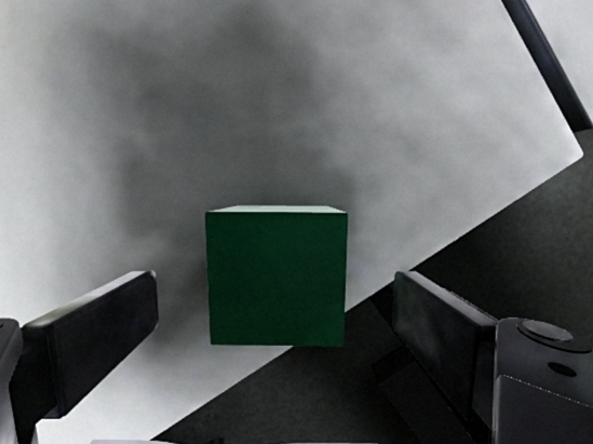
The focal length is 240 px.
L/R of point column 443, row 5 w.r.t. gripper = right
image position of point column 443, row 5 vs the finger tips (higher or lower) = higher
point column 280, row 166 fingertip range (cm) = 6.3
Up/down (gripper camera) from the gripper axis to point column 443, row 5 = up
